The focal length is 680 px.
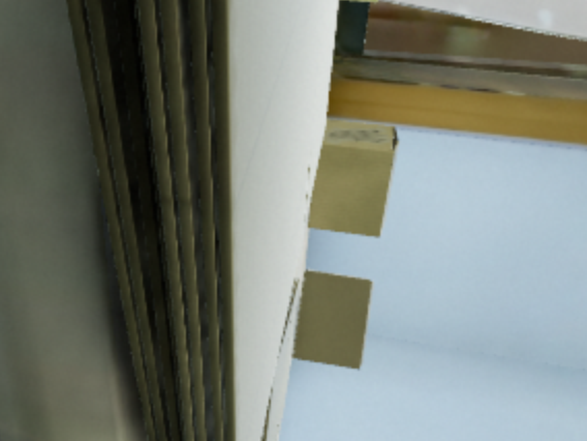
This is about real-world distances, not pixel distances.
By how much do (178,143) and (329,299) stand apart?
894mm

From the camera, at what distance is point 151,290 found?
164 millimetres

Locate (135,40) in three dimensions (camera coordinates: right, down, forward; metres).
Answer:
(-0.028, -0.032, 0.118)

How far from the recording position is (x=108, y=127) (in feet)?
0.417

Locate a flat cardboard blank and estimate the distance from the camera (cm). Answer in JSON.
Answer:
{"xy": [236, 81], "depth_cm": 11.9}

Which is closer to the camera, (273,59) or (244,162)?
(244,162)

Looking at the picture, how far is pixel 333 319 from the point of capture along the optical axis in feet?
3.285

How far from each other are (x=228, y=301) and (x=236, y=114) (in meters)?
0.046

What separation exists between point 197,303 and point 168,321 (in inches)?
0.83

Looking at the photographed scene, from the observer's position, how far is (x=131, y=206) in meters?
0.140

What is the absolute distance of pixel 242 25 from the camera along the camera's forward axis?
11.7cm

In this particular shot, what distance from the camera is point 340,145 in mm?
871

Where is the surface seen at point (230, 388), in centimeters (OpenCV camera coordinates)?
(-1.6, 4.3, 17.3)

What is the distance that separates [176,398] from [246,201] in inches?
2.86

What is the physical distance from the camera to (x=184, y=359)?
16.7cm

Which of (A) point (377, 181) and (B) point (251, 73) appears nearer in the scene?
(B) point (251, 73)

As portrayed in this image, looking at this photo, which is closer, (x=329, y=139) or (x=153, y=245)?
(x=153, y=245)

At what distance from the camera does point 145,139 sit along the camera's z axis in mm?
131
